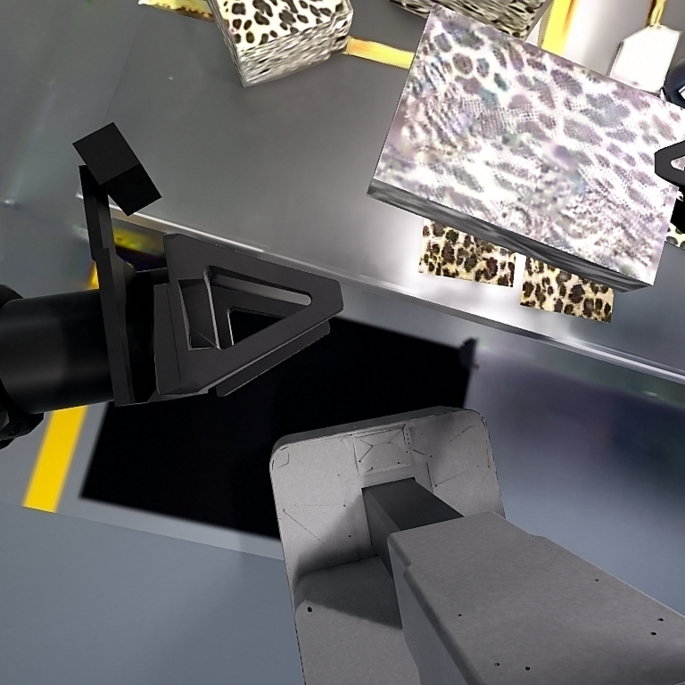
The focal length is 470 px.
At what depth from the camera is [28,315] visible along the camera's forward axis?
0.214 metres

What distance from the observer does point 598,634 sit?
1.189 ft

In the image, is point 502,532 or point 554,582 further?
point 502,532

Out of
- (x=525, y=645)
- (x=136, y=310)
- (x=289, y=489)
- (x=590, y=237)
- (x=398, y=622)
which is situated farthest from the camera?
(x=289, y=489)

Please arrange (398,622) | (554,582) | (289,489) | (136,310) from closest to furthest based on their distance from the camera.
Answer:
(136,310) < (554,582) < (398,622) < (289,489)

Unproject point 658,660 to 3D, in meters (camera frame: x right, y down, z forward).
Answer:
(0.216, 0.218, 0.323)

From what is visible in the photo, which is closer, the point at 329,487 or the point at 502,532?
the point at 502,532

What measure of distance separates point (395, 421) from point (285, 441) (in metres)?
0.253

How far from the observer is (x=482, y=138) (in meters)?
0.301

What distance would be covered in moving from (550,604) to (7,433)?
0.435 metres

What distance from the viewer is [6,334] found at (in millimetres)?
208

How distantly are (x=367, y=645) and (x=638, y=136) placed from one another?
33.74 inches

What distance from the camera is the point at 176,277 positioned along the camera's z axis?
0.632 feet

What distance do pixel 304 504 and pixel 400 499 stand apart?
23.3 centimetres

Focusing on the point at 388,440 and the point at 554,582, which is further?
the point at 388,440

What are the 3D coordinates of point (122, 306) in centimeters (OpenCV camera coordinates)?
(-9.4, -1.5, 20.1)

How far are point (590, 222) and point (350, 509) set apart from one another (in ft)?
2.815

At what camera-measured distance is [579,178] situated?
12.09 inches

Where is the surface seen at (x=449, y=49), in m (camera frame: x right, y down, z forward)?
(0.069, -0.188, 0.303)

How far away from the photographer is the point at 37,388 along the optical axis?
0.699 ft

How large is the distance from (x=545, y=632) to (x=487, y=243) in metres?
0.426

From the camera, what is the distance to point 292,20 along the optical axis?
53.8 centimetres

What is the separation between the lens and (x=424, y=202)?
0.982 feet
